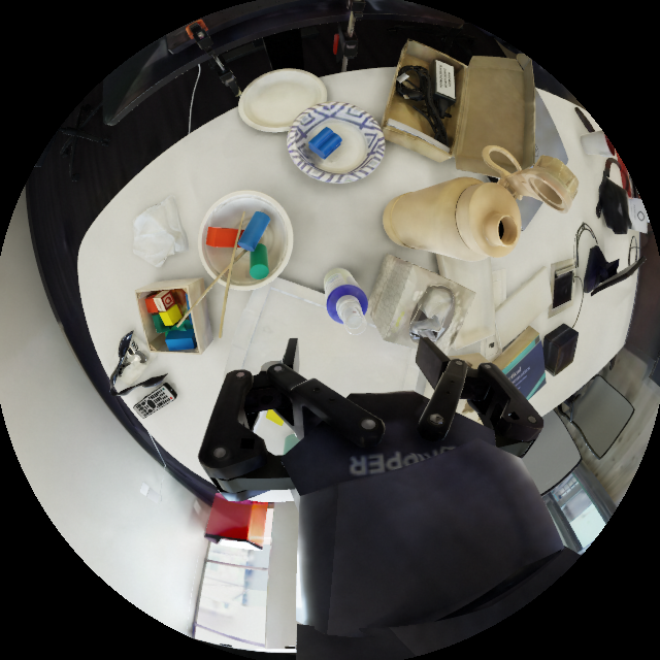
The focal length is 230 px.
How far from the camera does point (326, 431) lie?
3.13 inches

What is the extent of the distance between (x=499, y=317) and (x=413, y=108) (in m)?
0.466

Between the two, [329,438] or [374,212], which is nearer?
[329,438]

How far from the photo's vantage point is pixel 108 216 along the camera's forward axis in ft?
0.988

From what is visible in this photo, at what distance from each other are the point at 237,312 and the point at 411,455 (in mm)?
409

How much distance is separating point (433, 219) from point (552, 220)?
0.511 meters

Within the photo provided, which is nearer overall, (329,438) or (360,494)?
(360,494)

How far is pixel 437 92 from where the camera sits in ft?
0.737

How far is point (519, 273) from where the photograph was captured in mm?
404

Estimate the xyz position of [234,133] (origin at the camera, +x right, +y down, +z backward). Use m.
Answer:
(-0.166, -0.341, -0.278)

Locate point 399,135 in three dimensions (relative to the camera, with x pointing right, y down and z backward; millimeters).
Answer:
(110, -307, -266)

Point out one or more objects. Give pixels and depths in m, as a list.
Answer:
- power adapter cables (431,93): 0.229 m
- water bottle (411,213): 0.242 m
- patterned paper plate (359,153): 0.308 m

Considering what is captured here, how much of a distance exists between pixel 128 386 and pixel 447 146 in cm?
92.8

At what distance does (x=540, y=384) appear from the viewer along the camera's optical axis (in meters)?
0.492

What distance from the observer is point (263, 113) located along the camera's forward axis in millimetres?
265

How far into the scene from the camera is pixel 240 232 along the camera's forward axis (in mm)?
327

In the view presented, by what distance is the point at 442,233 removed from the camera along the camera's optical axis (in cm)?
19.1

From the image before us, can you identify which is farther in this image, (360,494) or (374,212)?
(374,212)
